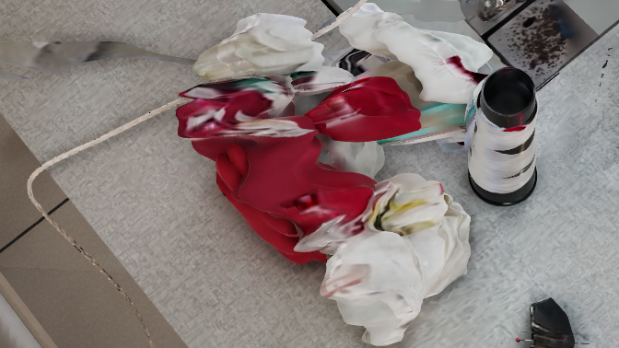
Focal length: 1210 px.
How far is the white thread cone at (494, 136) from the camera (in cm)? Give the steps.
Physical size: about 4.0 cm
Edge pixels: (472, 136), (535, 137)
Apparent size = sqrt((535 - 472)^2 + (137 - 136)^2) = 63 px
Depth = focal length * physical size / apparent size = 1210 * 4.0 / 63 = 76.8 cm
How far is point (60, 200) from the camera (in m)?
1.71
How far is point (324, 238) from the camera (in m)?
0.77
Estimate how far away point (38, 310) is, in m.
1.65
